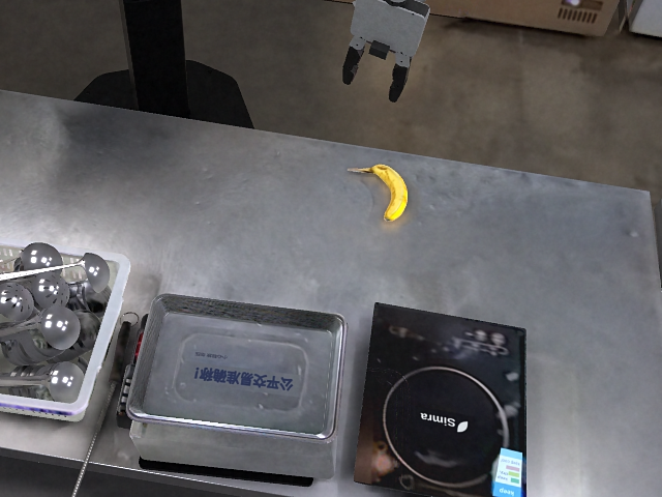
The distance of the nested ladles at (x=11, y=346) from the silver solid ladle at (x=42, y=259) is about 0.16m.
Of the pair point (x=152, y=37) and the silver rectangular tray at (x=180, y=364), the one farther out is point (x=152, y=37).
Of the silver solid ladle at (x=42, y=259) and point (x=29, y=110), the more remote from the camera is point (x=29, y=110).
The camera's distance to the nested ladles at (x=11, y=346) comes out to 1.40m.
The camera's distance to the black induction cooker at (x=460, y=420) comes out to 1.47m.
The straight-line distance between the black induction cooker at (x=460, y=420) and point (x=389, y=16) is 0.87m.
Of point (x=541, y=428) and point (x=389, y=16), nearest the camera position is point (x=541, y=428).
